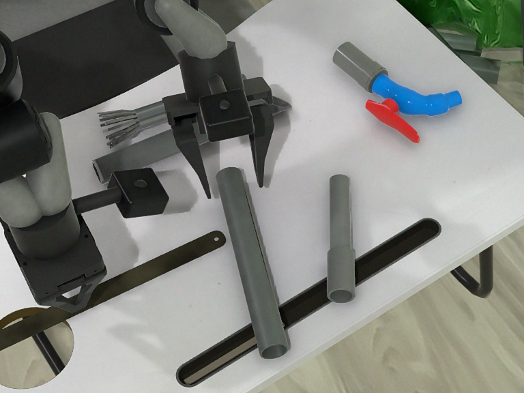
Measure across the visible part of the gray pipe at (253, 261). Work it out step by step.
Real size ~ 2.8 cm
Endpoints: (237, 266), (265, 259)
Apparent size = sqrt((265 - 237)**2 + (266 - 259)**2) = 29 px
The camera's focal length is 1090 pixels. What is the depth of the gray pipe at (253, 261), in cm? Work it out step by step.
Depth = focal length * real size / apparent size = 1090 * 2.8 / 29 = 105.2 cm
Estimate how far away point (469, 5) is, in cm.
150.0
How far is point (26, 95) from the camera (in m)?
1.30
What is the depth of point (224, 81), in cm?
102.7
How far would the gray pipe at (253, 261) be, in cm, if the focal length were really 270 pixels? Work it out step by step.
Depth = focal length * real size / apparent size = 270 * 2.8 / 29 = 26.1 cm
